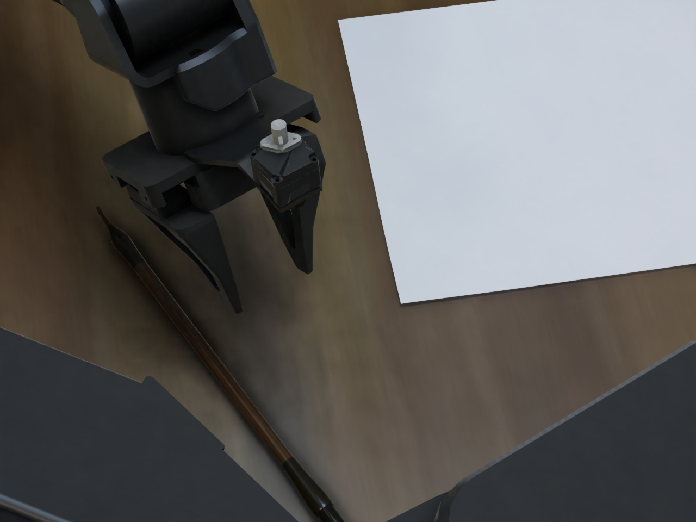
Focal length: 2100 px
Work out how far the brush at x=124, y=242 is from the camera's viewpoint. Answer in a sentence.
The depth is 1186 mm.
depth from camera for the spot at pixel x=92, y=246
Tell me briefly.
Looks like 1197 mm.
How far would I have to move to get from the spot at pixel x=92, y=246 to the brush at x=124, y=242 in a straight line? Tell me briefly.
Just about 22 mm.
